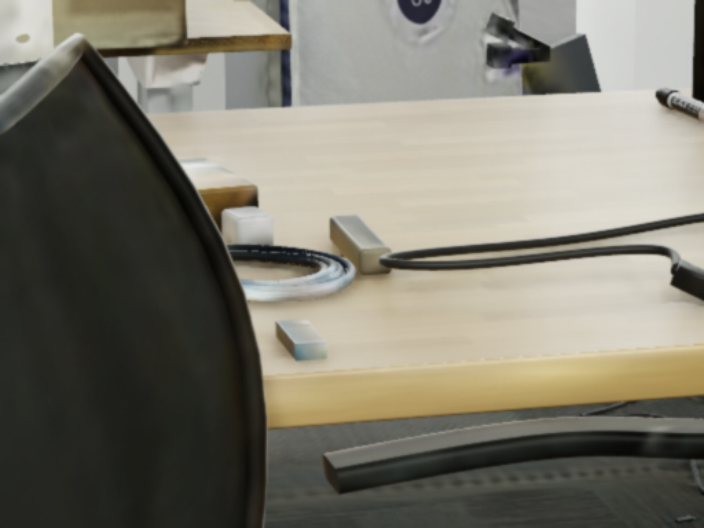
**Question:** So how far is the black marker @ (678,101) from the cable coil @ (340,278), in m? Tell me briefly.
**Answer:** About 0.74 meters, straight-line.

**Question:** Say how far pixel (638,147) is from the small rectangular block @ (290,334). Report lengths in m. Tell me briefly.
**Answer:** approx 0.73 meters

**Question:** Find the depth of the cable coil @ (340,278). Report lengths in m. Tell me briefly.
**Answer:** Depth: 1.94 meters.

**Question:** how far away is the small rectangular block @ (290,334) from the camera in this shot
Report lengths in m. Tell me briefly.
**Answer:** About 1.79 meters.

